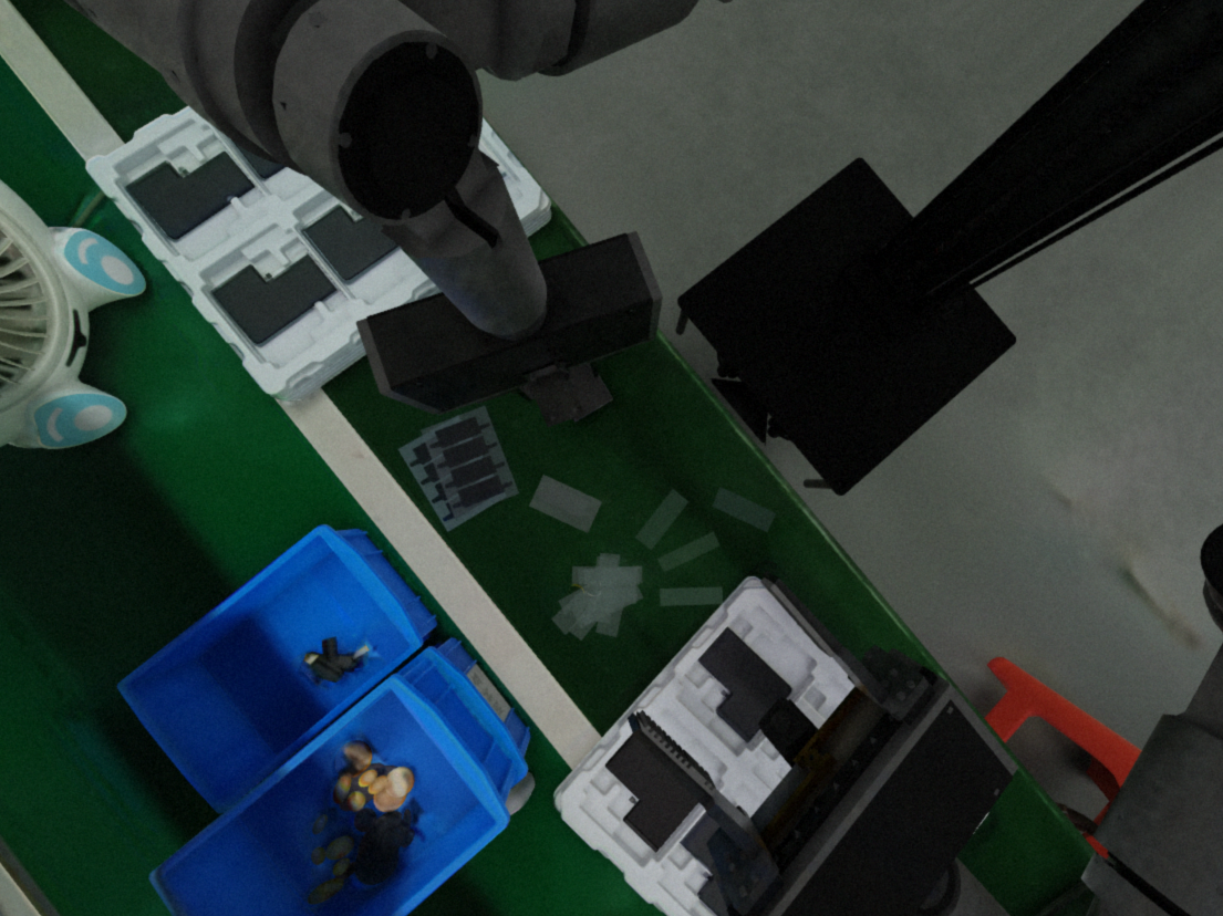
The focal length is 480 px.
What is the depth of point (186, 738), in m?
0.388
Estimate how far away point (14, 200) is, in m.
0.382
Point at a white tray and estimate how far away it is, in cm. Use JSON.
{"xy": [319, 339], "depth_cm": 44.5}
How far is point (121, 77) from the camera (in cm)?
48.6
